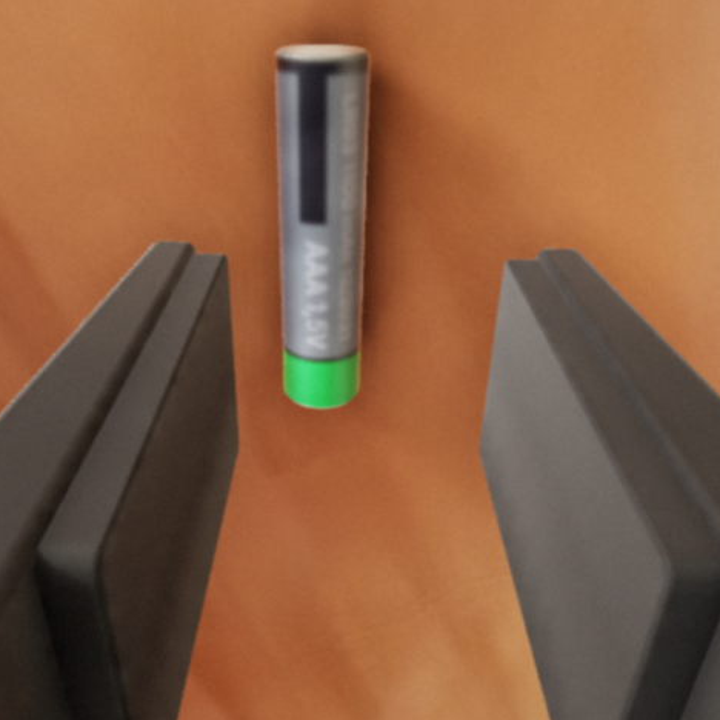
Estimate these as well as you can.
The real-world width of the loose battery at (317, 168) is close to 1 cm.
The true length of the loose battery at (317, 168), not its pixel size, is 4 cm.
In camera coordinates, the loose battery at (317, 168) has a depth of 8 cm.
